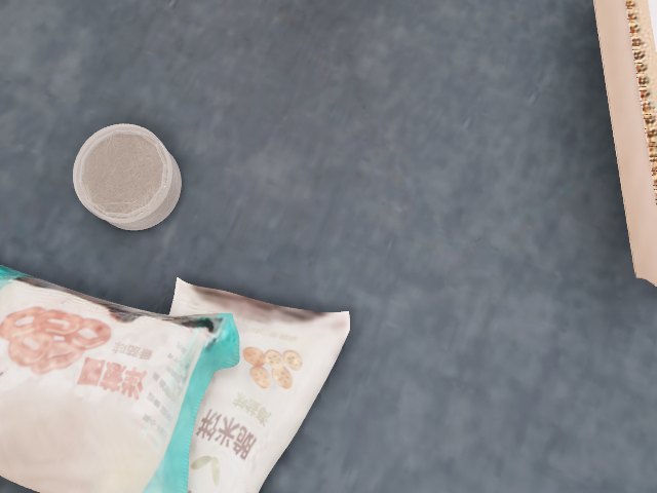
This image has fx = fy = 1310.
* **camera range to the surface at (118, 349) (metres):** 0.779
* **3D distance between the surface at (647, 221) and the surface at (118, 349) (metres):** 0.318
* **the surface at (110, 376) z distance from camera (metres):** 0.770
* **the surface at (651, 35) depth estimate (metres):** 0.832
* **the surface at (110, 376) ↔ the surface at (166, 351) distance (metres):** 0.036
* **estimated depth of the surface at (51, 487) (metres):** 0.781
